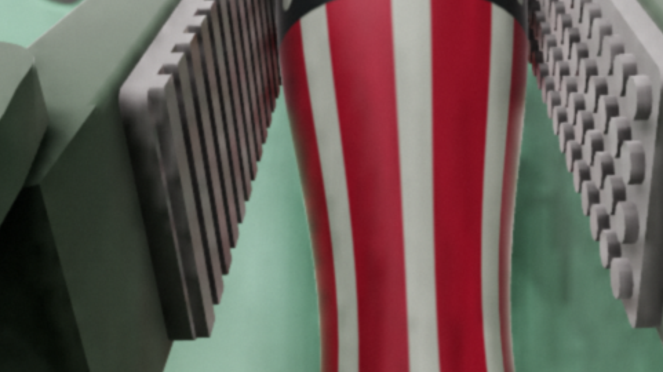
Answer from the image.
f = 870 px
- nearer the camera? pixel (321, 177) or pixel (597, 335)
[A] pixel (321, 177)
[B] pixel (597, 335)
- [A]
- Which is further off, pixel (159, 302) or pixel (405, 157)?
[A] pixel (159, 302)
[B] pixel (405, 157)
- [B]
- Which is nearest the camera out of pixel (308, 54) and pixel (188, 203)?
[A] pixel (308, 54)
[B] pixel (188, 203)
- [B]
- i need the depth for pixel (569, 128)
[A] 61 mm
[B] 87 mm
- [B]
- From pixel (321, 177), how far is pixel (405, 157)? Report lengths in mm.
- 10 mm
